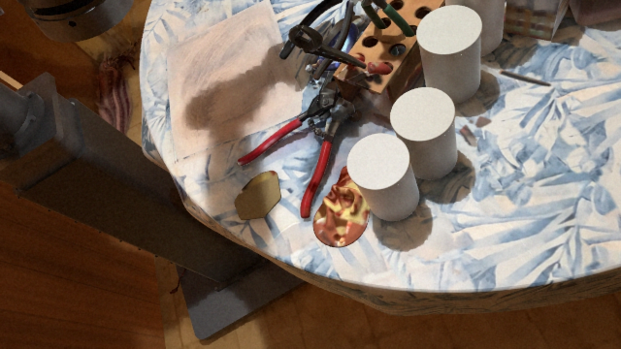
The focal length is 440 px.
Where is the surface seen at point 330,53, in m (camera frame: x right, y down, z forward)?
(0.025, -0.155, 0.565)

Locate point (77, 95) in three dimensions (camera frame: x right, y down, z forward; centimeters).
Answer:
(-99.9, -33.9, 189.0)

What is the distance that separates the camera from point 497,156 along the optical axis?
1.901 feet

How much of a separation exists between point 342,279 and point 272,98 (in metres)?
0.33

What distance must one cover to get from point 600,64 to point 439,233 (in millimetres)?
314

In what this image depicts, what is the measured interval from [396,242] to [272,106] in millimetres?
316

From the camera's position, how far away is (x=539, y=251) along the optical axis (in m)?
0.52

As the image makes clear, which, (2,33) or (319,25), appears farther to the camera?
(2,33)

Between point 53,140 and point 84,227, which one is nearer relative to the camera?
point 53,140

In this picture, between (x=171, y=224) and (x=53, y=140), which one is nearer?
(x=53, y=140)

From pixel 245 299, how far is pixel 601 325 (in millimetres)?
972

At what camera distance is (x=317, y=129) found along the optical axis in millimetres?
653

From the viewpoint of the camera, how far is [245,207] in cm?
66.8

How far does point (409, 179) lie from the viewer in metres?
0.52

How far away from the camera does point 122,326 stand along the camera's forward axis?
4.292 ft

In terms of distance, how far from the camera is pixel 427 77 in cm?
61.0

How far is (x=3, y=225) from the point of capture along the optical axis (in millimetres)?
1070

